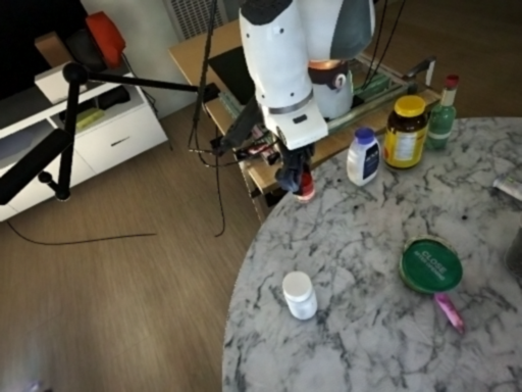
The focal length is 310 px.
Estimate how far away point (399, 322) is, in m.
0.521
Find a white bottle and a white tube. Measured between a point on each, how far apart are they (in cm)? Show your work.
White bottle: pixel (363, 164), depth: about 66.7 cm
White tube: pixel (508, 188), depth: about 61.4 cm
Difference in the image plane: about 27.5 cm
Depth difference = 66.7 - 61.4 = 5.3 cm
Straight-line distance = sqrt(difference in the image plane^2 + depth difference^2) = sqrt(27.5^2 + 5.3^2) = 28.0 cm
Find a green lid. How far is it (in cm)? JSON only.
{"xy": [423, 263], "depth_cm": 50.5}
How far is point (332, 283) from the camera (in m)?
0.589
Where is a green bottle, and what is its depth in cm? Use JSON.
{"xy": [438, 134], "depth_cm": 70.9}
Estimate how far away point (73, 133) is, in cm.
69.4
